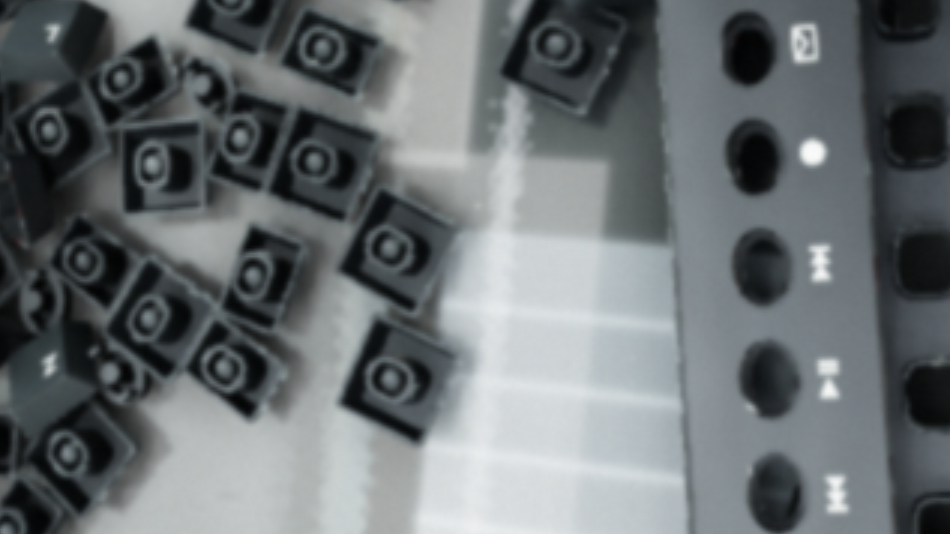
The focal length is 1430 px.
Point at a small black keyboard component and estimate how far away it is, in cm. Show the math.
Position in the image: (112, 367)
Edges: (93, 349), (141, 398)
Apparent size = sqrt((141 - 93)**2 + (398 - 349)**2) = 69 px
Physical size ~ 1.3 cm
Distance from the camera = focal length * physical size / apparent size = 1430 * 1.3 / 69 = 26.9 cm
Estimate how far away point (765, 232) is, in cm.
21.5
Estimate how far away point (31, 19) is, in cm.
27.5
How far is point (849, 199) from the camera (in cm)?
20.6
